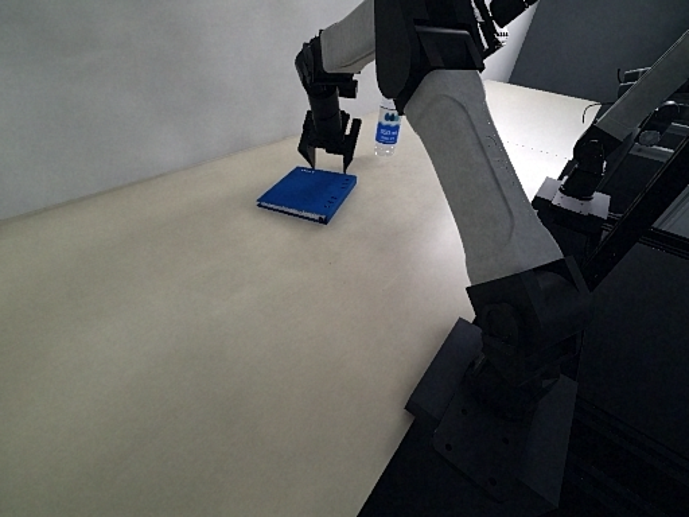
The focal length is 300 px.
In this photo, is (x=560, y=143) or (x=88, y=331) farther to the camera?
(x=560, y=143)

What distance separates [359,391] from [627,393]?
1.093 feet

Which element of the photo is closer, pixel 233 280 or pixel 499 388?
pixel 499 388

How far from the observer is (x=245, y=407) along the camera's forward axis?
31.0 cm

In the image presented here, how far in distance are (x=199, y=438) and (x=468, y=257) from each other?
307 mm

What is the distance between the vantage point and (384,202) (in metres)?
0.658

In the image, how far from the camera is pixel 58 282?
415 millimetres

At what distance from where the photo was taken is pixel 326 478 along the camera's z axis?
0.885 feet

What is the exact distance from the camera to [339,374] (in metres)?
0.346

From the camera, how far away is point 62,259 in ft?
1.473

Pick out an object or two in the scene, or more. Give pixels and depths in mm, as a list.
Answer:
- blue binder (291, 197): 609 mm

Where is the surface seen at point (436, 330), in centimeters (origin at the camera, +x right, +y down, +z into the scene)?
(12.5, 9.7, 40.5)

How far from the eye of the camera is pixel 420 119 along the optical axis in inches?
11.75

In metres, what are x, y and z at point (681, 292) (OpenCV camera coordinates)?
(0.588, 0.060, 0.522)

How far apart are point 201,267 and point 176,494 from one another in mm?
289

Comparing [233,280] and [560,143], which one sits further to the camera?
[560,143]

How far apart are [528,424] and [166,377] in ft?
1.234

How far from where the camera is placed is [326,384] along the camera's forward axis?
33.6cm
